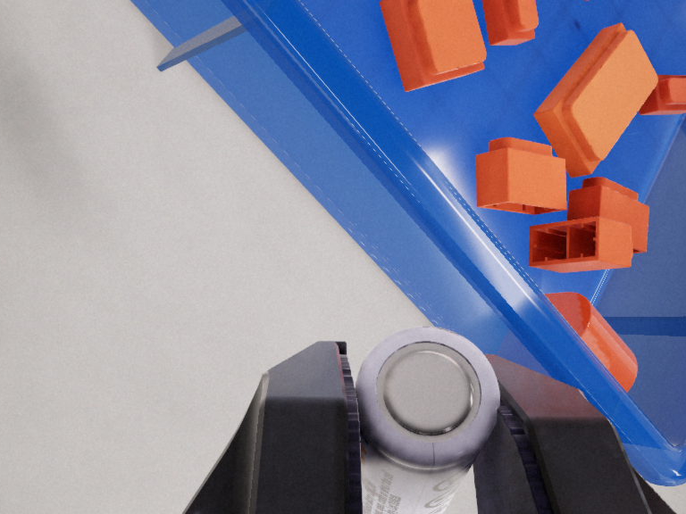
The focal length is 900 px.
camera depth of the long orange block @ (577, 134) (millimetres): 341
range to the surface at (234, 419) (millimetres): 257
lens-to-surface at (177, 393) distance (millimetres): 247
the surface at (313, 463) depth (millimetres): 68
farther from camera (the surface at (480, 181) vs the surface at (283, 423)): surface at (480, 181)
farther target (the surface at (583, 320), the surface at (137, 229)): surface at (583, 320)
